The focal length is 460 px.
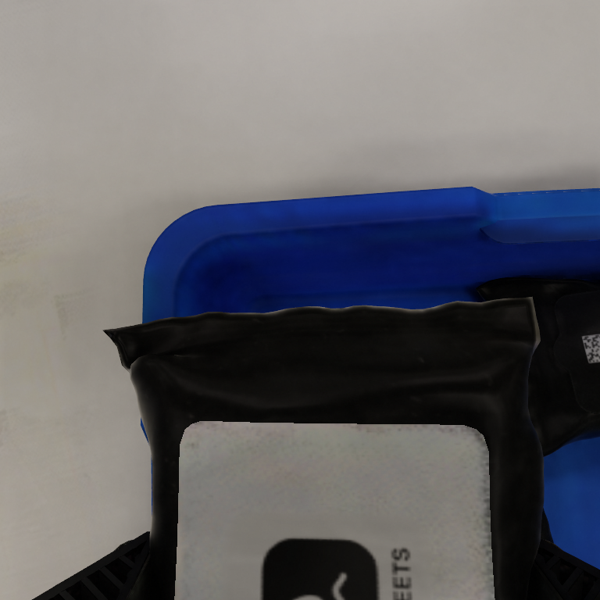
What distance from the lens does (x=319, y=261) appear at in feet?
0.61

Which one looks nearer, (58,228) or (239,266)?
(239,266)

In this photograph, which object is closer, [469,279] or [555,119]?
[469,279]

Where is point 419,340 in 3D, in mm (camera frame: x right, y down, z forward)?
(24, 8, 91)

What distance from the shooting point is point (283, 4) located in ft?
0.81

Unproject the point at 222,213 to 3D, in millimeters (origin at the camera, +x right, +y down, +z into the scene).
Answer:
(-26, -29, 156)

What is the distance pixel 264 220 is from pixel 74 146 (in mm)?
143

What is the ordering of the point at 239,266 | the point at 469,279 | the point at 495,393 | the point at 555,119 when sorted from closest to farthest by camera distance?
1. the point at 495,393
2. the point at 239,266
3. the point at 469,279
4. the point at 555,119

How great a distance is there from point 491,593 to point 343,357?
1.85 inches

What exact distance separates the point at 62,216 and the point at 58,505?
143 mm

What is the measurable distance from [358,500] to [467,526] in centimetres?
1.9

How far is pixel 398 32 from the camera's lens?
245 millimetres

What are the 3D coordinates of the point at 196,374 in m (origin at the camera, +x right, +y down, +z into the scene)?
(-0.020, 0.014, 0.089)

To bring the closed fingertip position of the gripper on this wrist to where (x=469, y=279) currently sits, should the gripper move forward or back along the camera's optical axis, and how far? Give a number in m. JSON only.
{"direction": "forward", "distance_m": 0.111}

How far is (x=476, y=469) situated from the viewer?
8.0 cm

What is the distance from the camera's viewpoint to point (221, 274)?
0.600ft

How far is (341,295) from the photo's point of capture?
0.23 meters

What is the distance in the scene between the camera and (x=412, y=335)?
9.3 cm

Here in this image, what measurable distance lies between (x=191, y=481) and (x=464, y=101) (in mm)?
234

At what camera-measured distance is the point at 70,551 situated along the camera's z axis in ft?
0.74

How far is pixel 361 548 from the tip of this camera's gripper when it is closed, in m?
0.03

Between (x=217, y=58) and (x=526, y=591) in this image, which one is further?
(x=217, y=58)

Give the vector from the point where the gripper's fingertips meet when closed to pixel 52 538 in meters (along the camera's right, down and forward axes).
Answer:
(-0.127, 0.056, 0.115)

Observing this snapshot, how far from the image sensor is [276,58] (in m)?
0.24

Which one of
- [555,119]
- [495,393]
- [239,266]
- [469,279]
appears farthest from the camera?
[555,119]

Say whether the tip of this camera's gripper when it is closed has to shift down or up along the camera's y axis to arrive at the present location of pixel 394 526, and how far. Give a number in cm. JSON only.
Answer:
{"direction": "up", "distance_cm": 2.0}

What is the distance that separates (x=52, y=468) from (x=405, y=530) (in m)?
0.21
